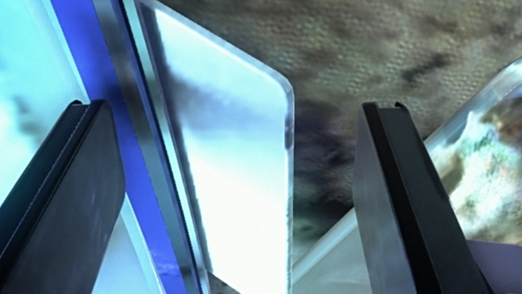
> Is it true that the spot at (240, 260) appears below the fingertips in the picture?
yes
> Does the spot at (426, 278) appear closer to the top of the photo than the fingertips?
no
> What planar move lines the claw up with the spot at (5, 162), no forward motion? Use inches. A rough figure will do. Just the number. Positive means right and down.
(-2, +0)
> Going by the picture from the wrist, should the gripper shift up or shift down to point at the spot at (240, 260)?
down
